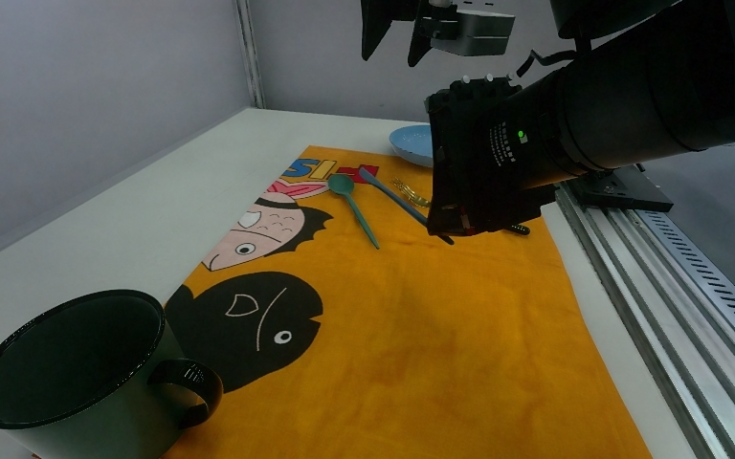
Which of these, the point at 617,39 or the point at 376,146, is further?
the point at 376,146

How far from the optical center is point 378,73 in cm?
84.2

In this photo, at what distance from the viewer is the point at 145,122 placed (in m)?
0.607

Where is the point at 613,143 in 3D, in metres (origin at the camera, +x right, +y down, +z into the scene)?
(0.105, -0.036, 0.139)

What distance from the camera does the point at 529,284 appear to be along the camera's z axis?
361 millimetres

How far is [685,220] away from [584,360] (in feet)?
1.165

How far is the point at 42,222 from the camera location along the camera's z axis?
446 mm

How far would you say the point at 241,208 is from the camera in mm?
480

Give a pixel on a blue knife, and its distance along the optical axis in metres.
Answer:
(411, 209), 0.335 metres

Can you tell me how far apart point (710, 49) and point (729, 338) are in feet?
1.146

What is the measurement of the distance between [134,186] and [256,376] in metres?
0.427

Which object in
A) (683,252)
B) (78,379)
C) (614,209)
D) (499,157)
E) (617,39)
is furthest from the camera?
(614,209)

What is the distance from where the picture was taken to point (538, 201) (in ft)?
0.760

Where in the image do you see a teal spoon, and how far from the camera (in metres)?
(341, 180), 0.527 metres

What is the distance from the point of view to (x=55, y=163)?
1.544ft

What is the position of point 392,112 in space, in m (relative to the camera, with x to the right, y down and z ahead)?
(0.069, -0.319, 0.892)

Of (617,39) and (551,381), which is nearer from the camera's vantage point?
(617,39)

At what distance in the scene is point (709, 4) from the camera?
4.33 inches

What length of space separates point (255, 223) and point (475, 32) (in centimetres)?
34.6
